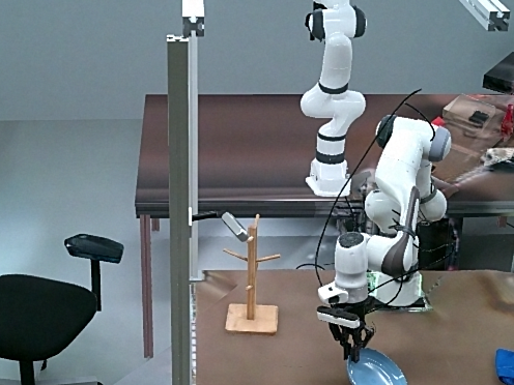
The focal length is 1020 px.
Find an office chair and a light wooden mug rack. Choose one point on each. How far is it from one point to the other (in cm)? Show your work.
Office chair: pixel (39, 325), depth: about 372.4 cm
Light wooden mug rack: pixel (260, 324), depth: about 321.0 cm
Difference across the image: about 79.4 cm
Depth difference = 372.4 - 321.0 = 51.4 cm
Straight-line distance = sqrt(difference across the image^2 + depth difference^2) = sqrt(79.4^2 + 51.4^2) = 94.6 cm
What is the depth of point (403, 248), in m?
2.716
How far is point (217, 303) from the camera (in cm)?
334.1
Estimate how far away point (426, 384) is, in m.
2.960
